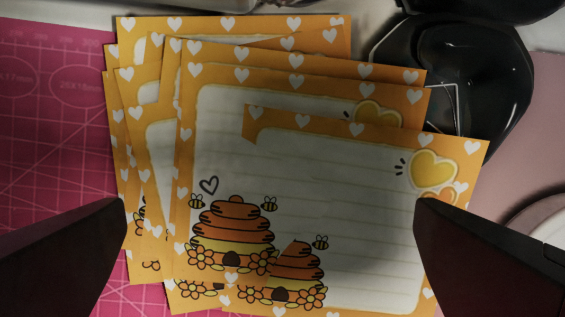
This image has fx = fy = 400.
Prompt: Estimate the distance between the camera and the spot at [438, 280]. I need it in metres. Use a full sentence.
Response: The spot at [438, 280] is at a depth of 0.091 meters.

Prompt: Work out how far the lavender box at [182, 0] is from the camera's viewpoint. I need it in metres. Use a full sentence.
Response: The distance between the lens and the lavender box at [182, 0] is 0.164 meters.

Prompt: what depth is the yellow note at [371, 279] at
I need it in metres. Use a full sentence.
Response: Looking through the camera, the yellow note at [371, 279] is about 0.178 meters away.

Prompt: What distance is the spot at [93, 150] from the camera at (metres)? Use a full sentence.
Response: From where the picture was taken, the spot at [93, 150] is about 0.177 meters away.

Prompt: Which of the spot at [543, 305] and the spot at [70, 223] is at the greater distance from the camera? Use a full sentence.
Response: As for the spot at [543, 305] and the spot at [70, 223], the farther away is the spot at [70, 223].

